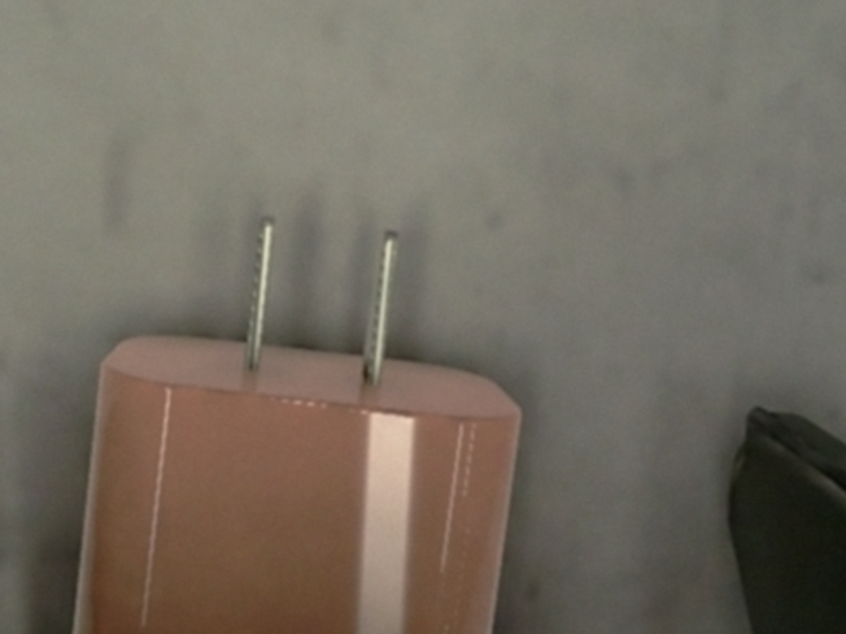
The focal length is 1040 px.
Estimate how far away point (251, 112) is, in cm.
12.2
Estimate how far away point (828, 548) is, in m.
0.090
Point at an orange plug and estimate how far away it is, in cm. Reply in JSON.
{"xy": [335, 620], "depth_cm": 9.9}
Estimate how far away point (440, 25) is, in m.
0.121
